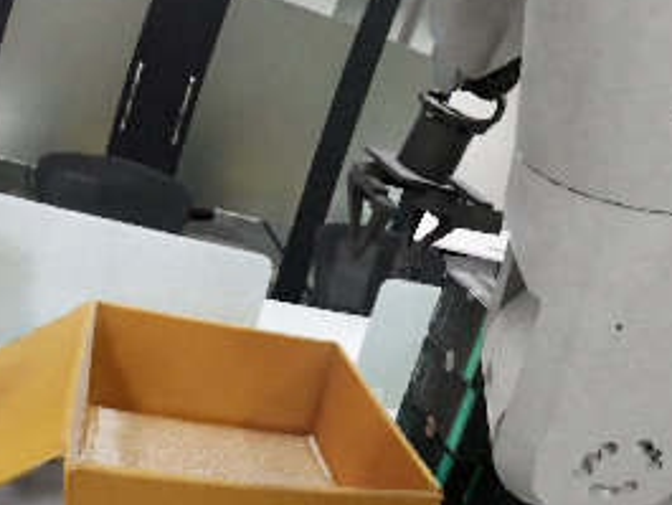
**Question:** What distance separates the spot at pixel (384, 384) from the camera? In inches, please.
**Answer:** about 52.9 inches

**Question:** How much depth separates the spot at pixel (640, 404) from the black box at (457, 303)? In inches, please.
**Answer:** about 25.3 inches

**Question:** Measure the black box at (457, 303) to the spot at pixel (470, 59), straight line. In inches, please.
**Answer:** about 18.8 inches

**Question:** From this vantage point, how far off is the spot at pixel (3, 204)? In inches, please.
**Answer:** about 39.6 inches

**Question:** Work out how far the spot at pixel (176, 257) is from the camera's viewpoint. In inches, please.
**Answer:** about 44.4 inches

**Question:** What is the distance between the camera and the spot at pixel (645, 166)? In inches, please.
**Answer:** about 7.5 inches

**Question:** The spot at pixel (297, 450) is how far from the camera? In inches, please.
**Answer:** about 43.4 inches

